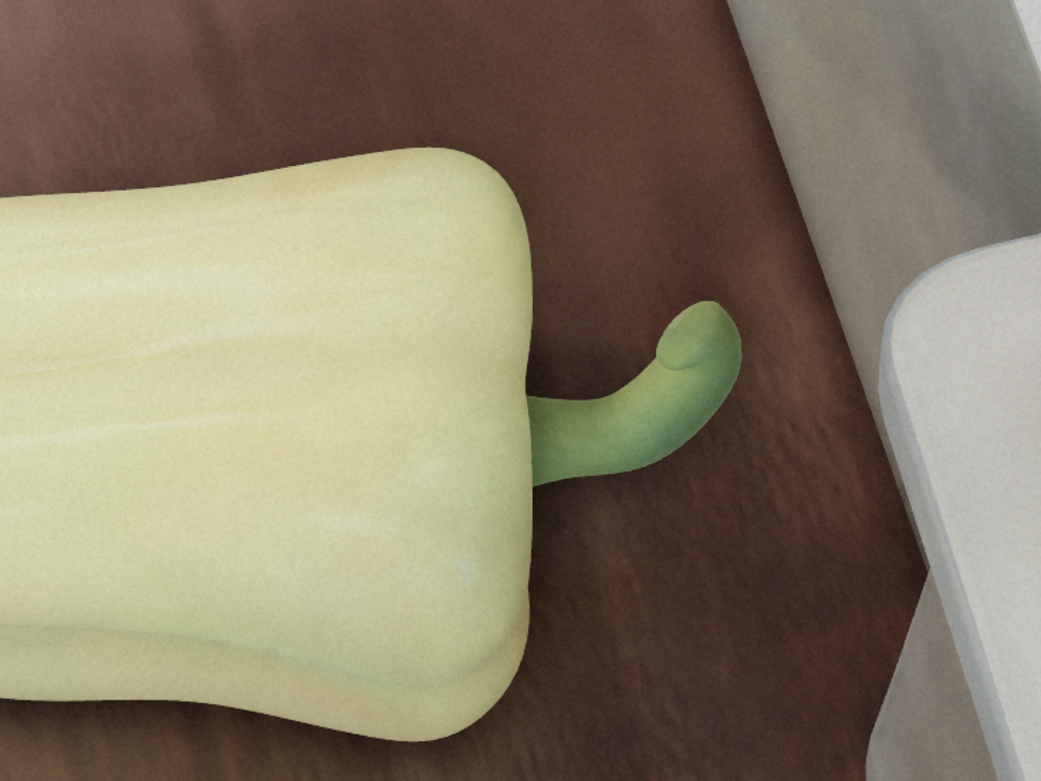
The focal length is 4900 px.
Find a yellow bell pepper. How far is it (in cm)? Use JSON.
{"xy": [290, 423], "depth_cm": 39.0}
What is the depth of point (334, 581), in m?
0.389
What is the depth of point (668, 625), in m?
0.428
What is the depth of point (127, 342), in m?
0.399
